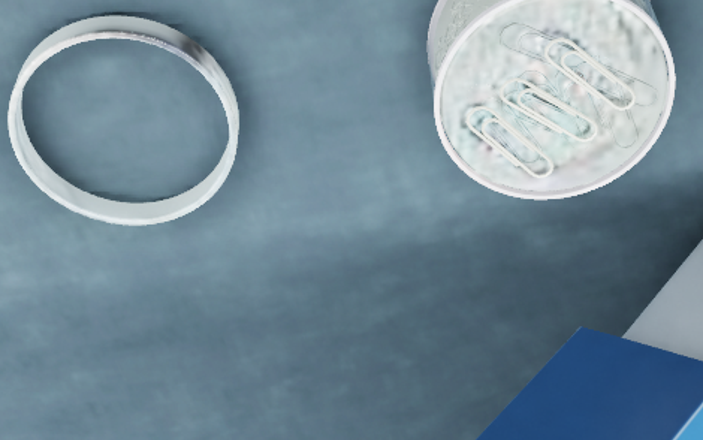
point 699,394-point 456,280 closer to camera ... Point 699,394.
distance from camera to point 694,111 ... 360 mm.
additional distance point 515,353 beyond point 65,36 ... 76 mm.
